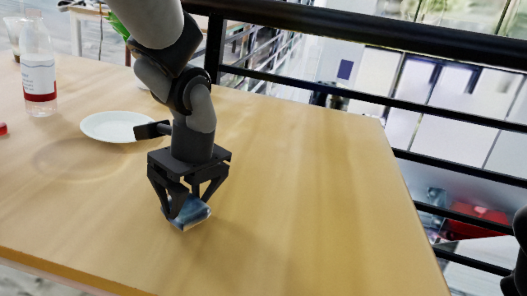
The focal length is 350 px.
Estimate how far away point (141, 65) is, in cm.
36.2
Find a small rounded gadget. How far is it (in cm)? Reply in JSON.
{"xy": [195, 215], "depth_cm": 49.5}
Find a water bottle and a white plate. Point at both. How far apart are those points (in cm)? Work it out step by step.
Water bottle: pixel (37, 64), depth ≈ 69.4 cm
White plate: pixel (115, 129), depth ≈ 73.9 cm
Offset across the image ≈ 18.7 cm
Depth offset = 73.9 − 69.4 = 4.5 cm
Total distance = √(offset across the image² + depth offset²) = √(18.7² + 4.5²) = 19.2 cm
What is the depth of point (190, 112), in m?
0.413
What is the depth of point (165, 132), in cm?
49.9
